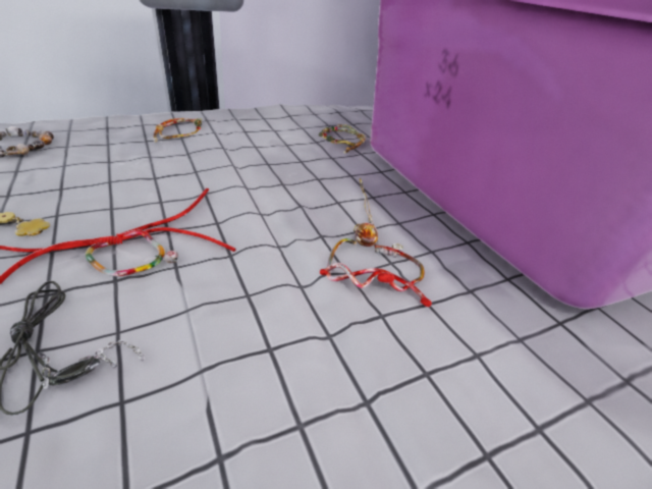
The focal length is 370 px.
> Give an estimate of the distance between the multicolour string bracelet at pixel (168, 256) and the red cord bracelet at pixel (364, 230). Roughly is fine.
0.15 meters
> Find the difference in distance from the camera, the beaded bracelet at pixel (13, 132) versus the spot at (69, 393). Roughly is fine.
0.21 meters
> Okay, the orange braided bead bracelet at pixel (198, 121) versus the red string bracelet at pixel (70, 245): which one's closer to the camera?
the red string bracelet
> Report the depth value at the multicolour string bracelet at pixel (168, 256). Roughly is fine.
0.27 meters
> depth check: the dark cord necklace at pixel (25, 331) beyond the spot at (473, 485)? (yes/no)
yes
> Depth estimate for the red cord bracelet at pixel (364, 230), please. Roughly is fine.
0.30 meters
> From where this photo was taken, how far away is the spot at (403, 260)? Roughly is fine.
0.29 meters
